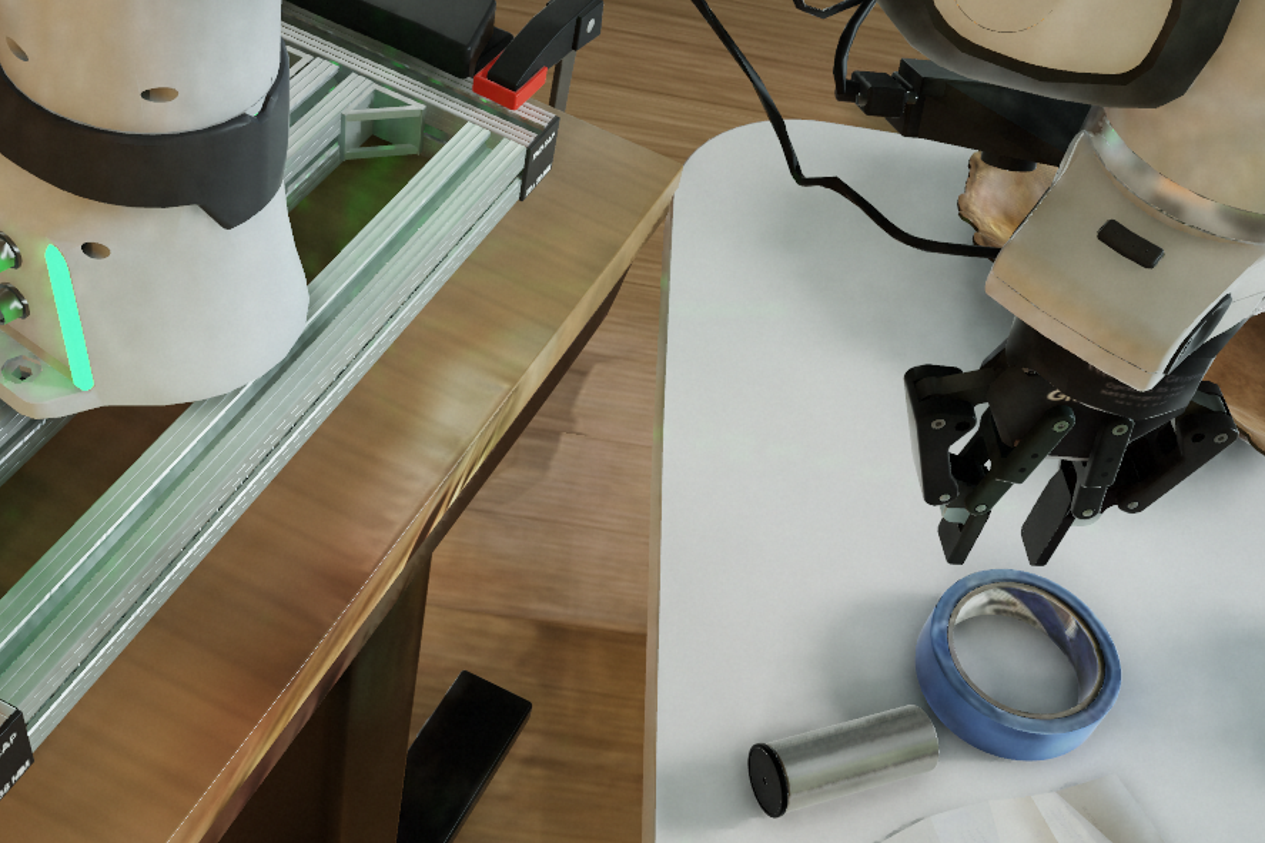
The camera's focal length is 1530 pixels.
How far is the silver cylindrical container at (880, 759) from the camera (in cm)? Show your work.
Actual span ≈ 8.7 cm
Edges: (751, 784), (936, 737)
Span in pixels = sqrt((936 - 751)^2 + (784 - 737)^2) = 191 px
Depth = focal length * actual span / span in pixels = 1530 * 8.7 / 191 = 69.7 cm
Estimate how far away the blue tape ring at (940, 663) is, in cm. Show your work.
Actual span ≈ 9.4 cm
Edges: (932, 610), (1100, 721)
Span in pixels = sqrt((1100 - 932)^2 + (721 - 610)^2) = 201 px
Depth = focal length * actual span / span in pixels = 1530 * 9.4 / 201 = 71.6 cm
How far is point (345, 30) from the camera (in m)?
0.903
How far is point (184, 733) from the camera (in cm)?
63.8
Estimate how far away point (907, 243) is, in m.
0.537
